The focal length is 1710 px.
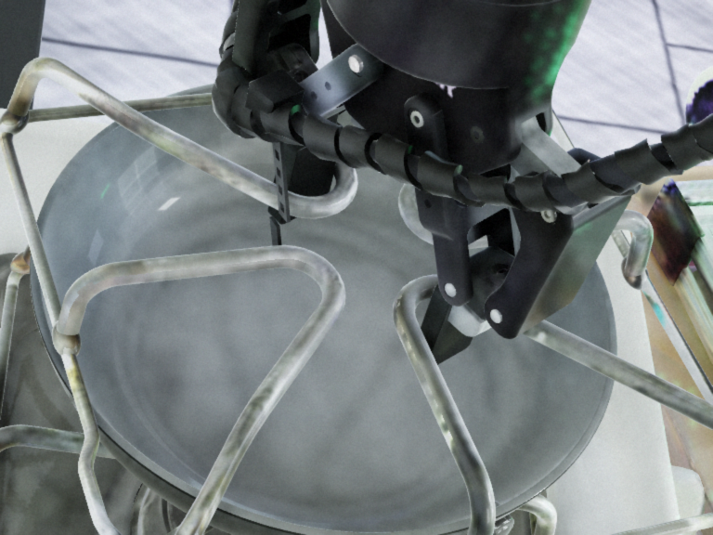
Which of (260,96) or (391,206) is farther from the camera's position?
(391,206)

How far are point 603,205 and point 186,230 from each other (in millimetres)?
228

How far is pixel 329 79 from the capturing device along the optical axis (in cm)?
50.9

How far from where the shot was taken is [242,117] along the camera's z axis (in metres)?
0.52

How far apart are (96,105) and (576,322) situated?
192 millimetres

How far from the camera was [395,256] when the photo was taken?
26.36 inches

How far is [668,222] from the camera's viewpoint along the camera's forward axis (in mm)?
897

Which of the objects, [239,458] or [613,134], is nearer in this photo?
[239,458]

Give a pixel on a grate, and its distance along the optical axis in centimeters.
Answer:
(97, 282), 52.5 centimeters

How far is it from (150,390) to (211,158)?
0.299 ft

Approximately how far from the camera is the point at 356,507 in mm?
588

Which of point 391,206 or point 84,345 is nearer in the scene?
point 84,345

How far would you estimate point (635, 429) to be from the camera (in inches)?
26.55

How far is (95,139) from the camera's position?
61.4 cm

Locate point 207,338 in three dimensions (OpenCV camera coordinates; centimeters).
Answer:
(-5.4, 2.6, 62.3)

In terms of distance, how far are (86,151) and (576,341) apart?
19.0 cm

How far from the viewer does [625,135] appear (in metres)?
2.21

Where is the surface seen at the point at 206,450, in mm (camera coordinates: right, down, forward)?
(-52, 63, 590)
